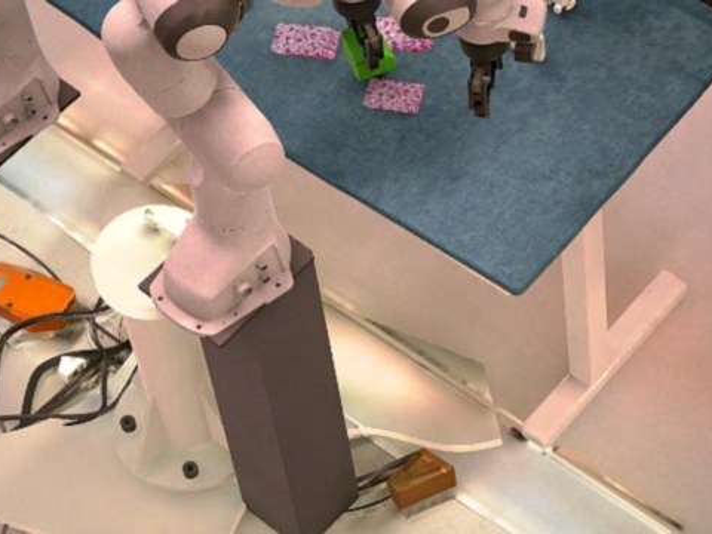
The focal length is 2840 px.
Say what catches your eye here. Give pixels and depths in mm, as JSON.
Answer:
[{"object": "orange box", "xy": [34, 289], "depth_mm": 5088}, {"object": "pink card", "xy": [411, 98], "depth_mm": 4362}, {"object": "orange-brown block", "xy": [410, 482], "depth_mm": 4765}]

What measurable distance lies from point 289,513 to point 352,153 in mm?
695

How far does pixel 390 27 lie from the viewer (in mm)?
4446

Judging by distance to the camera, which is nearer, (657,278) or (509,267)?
(509,267)

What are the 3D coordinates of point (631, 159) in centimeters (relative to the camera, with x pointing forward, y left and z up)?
(425.9, -41.3, 16.1)

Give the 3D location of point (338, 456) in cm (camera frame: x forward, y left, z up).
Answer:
(467.8, 2.8, -31.1)

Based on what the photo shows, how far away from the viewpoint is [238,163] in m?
3.862

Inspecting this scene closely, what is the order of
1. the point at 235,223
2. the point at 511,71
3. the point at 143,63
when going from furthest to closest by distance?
the point at 511,71, the point at 235,223, the point at 143,63

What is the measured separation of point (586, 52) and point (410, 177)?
1.156 feet

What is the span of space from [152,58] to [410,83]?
760mm

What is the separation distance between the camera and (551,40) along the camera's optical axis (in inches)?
173.34

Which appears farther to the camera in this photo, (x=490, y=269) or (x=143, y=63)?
(x=490, y=269)

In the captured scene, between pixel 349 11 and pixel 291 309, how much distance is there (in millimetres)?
456

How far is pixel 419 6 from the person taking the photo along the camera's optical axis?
3.843 metres

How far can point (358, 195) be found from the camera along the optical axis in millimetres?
4274

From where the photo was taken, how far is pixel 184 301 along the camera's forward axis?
13.600 ft

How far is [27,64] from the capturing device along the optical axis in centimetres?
433.6

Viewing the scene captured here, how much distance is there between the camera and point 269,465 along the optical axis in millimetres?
4588
